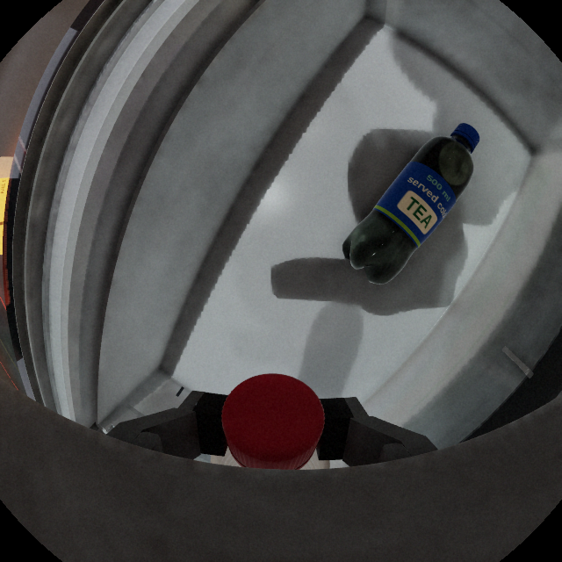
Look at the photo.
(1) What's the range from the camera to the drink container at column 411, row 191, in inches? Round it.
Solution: ~7 in
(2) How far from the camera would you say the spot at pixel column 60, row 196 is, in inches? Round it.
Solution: ~3 in
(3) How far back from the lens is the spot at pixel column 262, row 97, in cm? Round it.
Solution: ~17 cm
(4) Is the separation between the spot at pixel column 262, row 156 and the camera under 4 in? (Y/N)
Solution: N
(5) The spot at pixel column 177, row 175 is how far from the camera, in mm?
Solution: ~152 mm
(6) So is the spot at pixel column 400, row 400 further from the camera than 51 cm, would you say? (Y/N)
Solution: N
